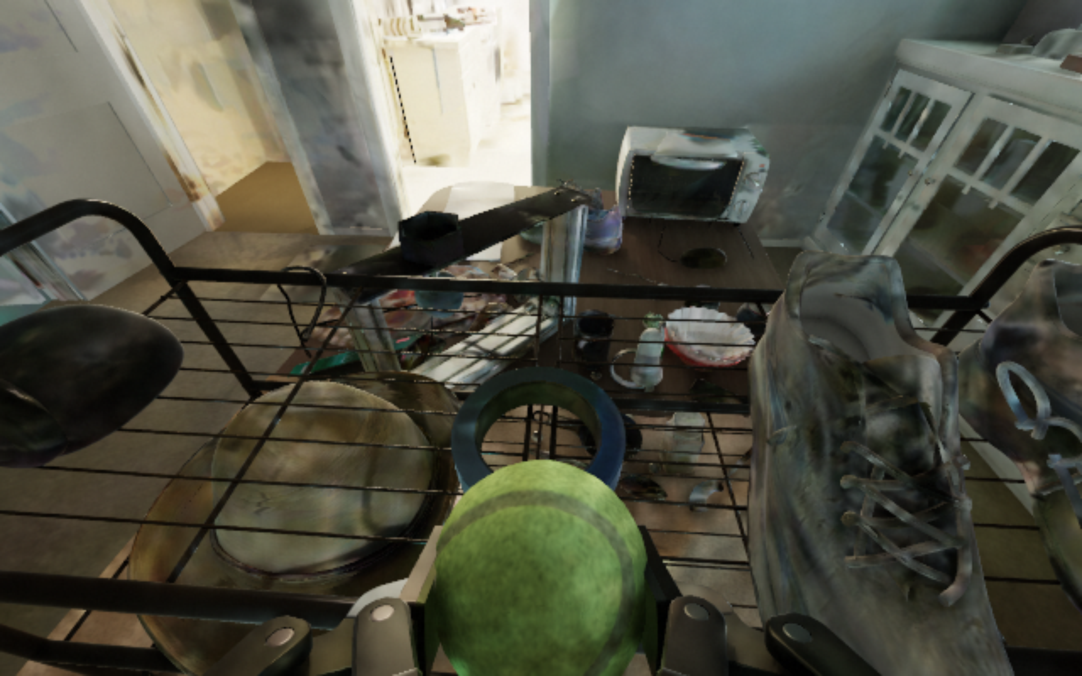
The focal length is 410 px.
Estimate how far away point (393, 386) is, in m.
0.52
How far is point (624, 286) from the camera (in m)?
0.40
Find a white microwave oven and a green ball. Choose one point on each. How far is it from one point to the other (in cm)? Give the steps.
White microwave oven: at (737, 181), depth ≈ 106.9 cm
Green ball: at (563, 543), depth ≈ 10.0 cm
Offset in the image plane ≈ 68.2 cm
Depth offset = 106.9 - 10.0 = 96.9 cm
Distance = √(offset in the image plane² + depth offset²) = √(68.2² + 96.9²) = 118.5 cm
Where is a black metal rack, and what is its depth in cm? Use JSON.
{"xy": [34, 646], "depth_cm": 32.4}
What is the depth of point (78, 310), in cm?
30.8
